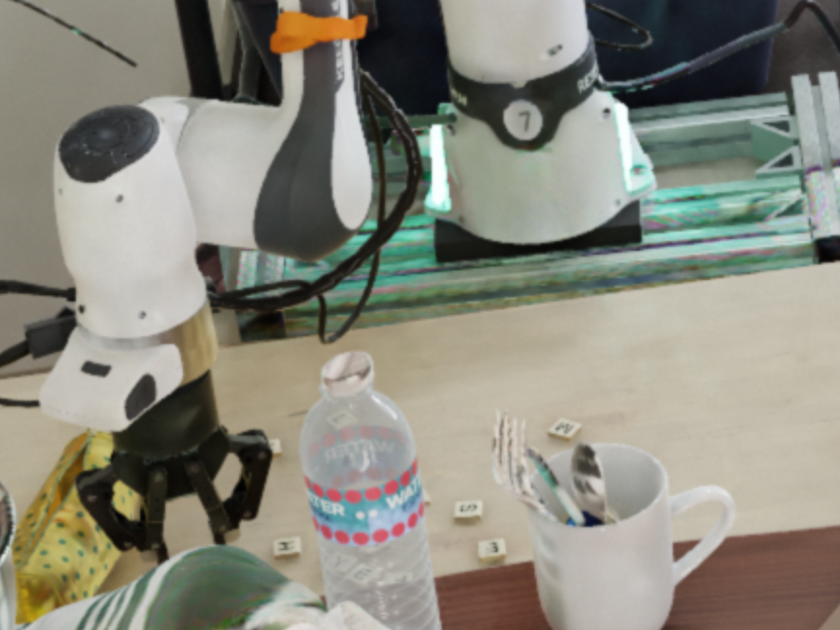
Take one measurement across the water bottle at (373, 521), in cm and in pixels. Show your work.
Real size ~ 6.3 cm
Opposite edges: (315, 531), (423, 513)
Apparent size = sqrt((423 - 315)**2 + (531 - 513)**2) = 109 px
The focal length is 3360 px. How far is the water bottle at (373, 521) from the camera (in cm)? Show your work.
Distance from the camera = focal length * real size / apparent size = 3360 * 6.3 / 109 = 194.2 cm
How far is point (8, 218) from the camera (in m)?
4.127
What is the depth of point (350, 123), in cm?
221.0
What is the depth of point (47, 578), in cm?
230.8
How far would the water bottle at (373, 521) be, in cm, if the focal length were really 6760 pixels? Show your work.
Distance from the camera = focal length * real size / apparent size = 6760 * 6.3 / 109 = 390.7 cm
